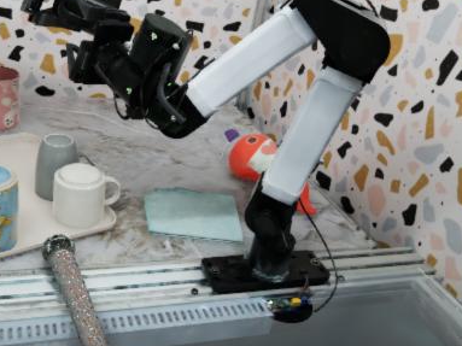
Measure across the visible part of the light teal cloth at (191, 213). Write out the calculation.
Actual size ≈ 16.9 cm
Opposite edges: (144, 208), (238, 218)
Apparent size = √((238 - 144)² + (218 - 208)²) = 95 px
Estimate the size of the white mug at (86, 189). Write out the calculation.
Actual size ≈ 10.7 cm
Opposite edges: (86, 164), (86, 227)
Apparent size = 227 - 164 = 63 px
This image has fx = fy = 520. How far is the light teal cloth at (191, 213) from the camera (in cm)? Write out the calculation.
Distance from the camera = focal length × actual size / apparent size = 520 × 16.9 / 95 = 92.5 cm
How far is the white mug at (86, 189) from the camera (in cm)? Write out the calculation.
Distance from the camera = focal length × actual size / apparent size = 520 × 10.7 / 63 = 88.3 cm
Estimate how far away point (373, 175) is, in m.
1.059
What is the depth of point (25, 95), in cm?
134.4
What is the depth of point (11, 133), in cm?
114.6
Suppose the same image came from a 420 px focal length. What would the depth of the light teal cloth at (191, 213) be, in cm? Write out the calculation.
Distance from the camera = focal length × actual size / apparent size = 420 × 16.9 / 95 = 74.7 cm
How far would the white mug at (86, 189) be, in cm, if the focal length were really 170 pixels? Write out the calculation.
Distance from the camera = focal length × actual size / apparent size = 170 × 10.7 / 63 = 28.9 cm
